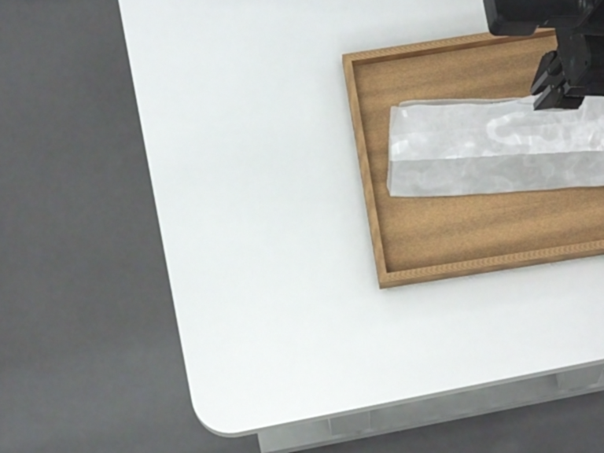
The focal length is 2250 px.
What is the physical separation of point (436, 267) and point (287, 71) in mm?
249

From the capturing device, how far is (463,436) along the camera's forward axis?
287.7 centimetres

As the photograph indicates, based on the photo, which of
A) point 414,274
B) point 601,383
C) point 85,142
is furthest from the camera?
point 85,142

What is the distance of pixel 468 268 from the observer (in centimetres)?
210.0

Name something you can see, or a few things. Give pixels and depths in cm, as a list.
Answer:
- wooden tray (356,111): 214.7 cm

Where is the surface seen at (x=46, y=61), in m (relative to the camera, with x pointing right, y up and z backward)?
(-0.346, 0.223, -3.035)

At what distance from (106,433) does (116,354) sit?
0.105m

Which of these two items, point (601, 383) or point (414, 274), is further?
point (601, 383)

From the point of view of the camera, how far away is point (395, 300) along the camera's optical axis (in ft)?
6.957

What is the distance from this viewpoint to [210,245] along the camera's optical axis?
214.2cm

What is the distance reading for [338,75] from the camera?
7.165 feet

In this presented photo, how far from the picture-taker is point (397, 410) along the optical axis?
2.802 meters

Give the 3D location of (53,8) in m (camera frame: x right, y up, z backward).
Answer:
(-0.339, 0.297, -3.056)

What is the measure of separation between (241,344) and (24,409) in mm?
854

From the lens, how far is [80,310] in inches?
115.66

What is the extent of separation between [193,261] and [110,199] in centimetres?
85.6

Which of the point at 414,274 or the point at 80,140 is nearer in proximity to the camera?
the point at 414,274

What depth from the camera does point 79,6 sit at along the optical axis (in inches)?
120.29
